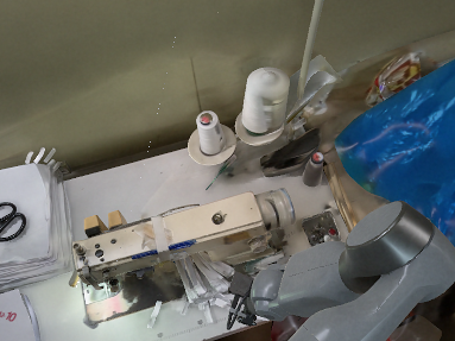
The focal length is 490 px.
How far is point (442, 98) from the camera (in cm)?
136.6
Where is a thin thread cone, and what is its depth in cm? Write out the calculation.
Location: (207, 131)
Opposite edges: (202, 111), (216, 153)
Apparent size = √((216 - 202)² + (153 - 111)²) = 44 px
Real size ≈ 11.7 cm
Depth = focal length · real size / apparent size = 490 · 11.7 / 44 = 130.3 cm
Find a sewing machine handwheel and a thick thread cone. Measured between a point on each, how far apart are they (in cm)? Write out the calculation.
Sewing machine handwheel: pixel (285, 201), depth ≈ 112.1 cm
Thick thread cone: pixel (261, 114), depth ≈ 120.5 cm
Gap in the image plane ≈ 21.6 cm
Depth gap = 120.5 - 112.1 = 8.4 cm
Straight-line distance = √(gap in the image plane² + depth gap²) = √(21.6² + 8.4²) = 23.2 cm
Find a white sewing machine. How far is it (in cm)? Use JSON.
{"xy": [114, 298], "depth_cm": 122.5}
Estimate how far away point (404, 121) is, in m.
1.33
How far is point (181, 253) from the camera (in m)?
1.09
